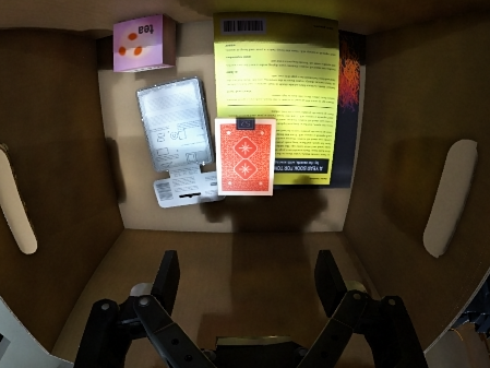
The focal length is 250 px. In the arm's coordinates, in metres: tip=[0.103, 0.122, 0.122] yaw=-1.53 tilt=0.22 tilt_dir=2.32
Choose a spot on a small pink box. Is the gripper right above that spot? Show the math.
Small pink box: pixel (157, 32)
Spot straight below the gripper: (263, 158)
Offset right in the picture ≈ -0.119 m
Offset up in the picture ≈ 0.146 m
Picture right, in the arm's axes = (cos(yaw), sin(yaw)) = (cos(-1.53), sin(-1.53)) = (0.041, -0.999)
Picture up, in the arm's axes = (-sin(yaw), cos(yaw)) = (0.999, 0.041)
Move = offset right · picture right + offset up · picture up = -0.119 · (0.041, -0.999) + 0.146 · (0.999, 0.041) = (0.141, 0.125) m
Goal = tip + move = (0.103, 0.122) + (0.141, 0.125) = (0.244, 0.247) m
Distance to move = √(0.141² + 0.125²) = 0.188 m
Lined up (within 0.02 m)? 0.188 ≥ 0.02, so no
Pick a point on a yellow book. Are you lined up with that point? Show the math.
Yellow book: pixel (303, 106)
Spot straight below the gripper: (263, 158)
Offset right in the picture ≈ 0.041 m
Offset up in the picture ≈ 0.057 m
Picture right, in the arm's axes = (cos(yaw), sin(yaw)) = (cos(-1.53), sin(-1.53)) = (0.041, -0.999)
Picture up, in the arm's axes = (-sin(yaw), cos(yaw)) = (0.999, 0.041)
Move = offset right · picture right + offset up · picture up = 0.041 · (0.041, -0.999) + 0.057 · (0.999, 0.041) = (0.059, -0.039) m
Goal = tip + move = (0.103, 0.122) + (0.059, -0.039) = (0.162, 0.083) m
Distance to move = √(0.059² + (-0.039)²) = 0.071 m
Lined up (within 0.02 m)? 0.071 ≥ 0.02, so no
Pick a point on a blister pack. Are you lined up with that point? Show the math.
Blister pack: pixel (179, 132)
Spot straight below the gripper: (263, 158)
Offset right in the picture ≈ -0.110 m
Offset up in the picture ≈ 0.017 m
Picture right, in the arm's axes = (cos(yaw), sin(yaw)) = (cos(-1.53), sin(-1.53)) = (0.041, -0.999)
Picture up, in the arm's axes = (-sin(yaw), cos(yaw)) = (0.999, 0.041)
Move = offset right · picture right + offset up · picture up = -0.110 · (0.041, -0.999) + 0.017 · (0.999, 0.041) = (0.012, 0.111) m
Goal = tip + move = (0.103, 0.122) + (0.012, 0.111) = (0.115, 0.233) m
Distance to move = √(0.012² + 0.111²) = 0.112 m
Lined up (within 0.02 m)? 0.112 ≥ 0.02, so no
